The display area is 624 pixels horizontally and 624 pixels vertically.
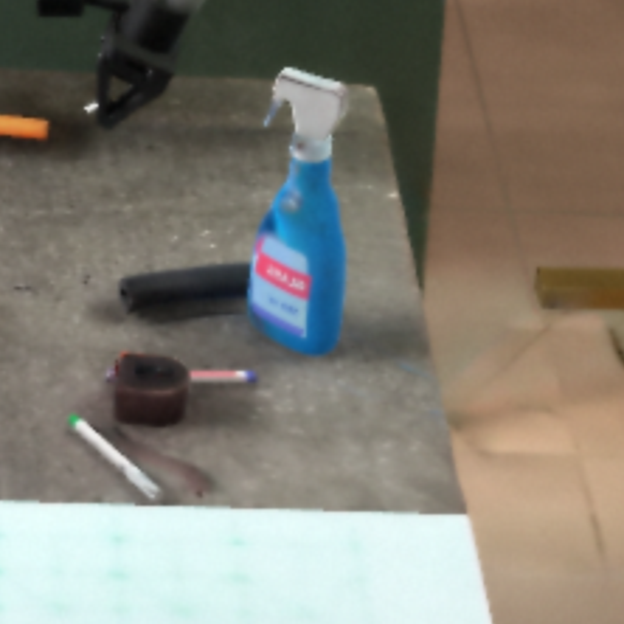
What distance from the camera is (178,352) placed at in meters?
3.483

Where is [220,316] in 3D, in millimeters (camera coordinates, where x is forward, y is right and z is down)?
(3542, -81, 4)

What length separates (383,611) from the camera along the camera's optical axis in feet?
10.412

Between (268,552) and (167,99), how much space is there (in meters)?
0.767

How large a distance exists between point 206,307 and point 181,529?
1.175 ft

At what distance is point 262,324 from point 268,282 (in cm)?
4.7

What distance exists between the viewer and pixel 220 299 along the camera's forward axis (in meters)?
3.566

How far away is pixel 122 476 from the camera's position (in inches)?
130.36

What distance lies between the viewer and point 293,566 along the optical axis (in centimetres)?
321.5

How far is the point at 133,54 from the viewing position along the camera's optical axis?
366.7 cm

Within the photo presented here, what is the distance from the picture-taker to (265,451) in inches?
132.44

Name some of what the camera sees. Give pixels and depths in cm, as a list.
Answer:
- black tube (139, 293): 351.4 cm
- blue spray bottle (316, 276): 345.0 cm
- white rectangular sheet (349, 600): 318.2 cm

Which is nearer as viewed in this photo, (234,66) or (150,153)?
(150,153)

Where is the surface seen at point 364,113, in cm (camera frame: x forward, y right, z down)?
(388.8, 5.1, -19.4)

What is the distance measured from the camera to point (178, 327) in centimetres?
351.9

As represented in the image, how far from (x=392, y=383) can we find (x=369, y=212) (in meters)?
0.296

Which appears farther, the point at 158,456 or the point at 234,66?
the point at 234,66
